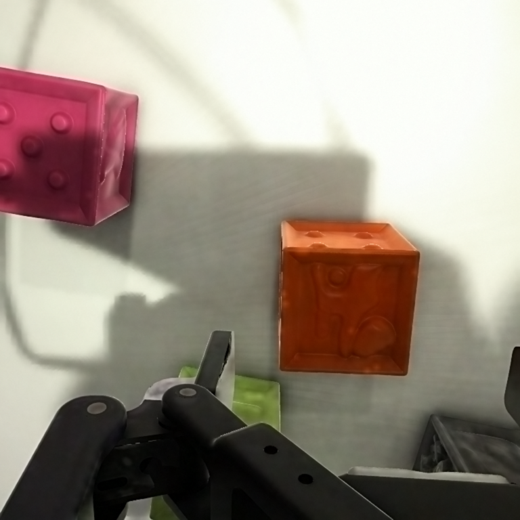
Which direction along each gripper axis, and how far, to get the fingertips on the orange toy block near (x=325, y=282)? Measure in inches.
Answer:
Approximately 0.4 in left, 0.4 in up and 1.4 in forward.
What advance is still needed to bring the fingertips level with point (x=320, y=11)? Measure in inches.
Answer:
3.4 in.
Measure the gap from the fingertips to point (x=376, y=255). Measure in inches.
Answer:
1.6 in.
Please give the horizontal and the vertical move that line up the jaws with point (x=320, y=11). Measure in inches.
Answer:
Just 0.5 in left and 4.7 in up.
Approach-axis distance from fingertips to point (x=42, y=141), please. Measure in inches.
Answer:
Looks like 1.5 in.
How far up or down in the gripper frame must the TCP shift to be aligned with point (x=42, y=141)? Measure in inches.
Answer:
Around 2.6 in up, I think.
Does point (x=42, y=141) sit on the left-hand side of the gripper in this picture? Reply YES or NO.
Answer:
YES
